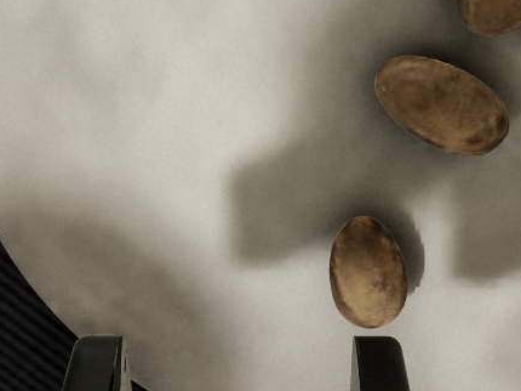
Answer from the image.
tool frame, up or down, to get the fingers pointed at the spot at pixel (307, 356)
Go down.
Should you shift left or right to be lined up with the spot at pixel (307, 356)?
Right for the spot at pixel (307, 356).
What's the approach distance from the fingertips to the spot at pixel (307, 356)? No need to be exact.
1 inch forward.
